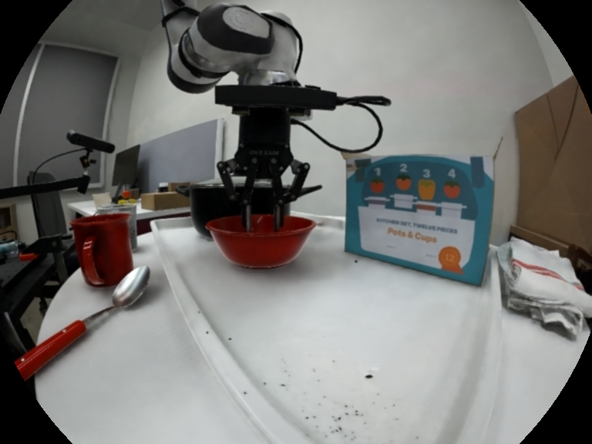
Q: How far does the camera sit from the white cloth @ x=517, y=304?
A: 13.4 cm from the camera.
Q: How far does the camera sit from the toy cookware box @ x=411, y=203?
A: 26.9 cm from the camera.
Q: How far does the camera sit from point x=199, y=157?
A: 131.2 cm from the camera.
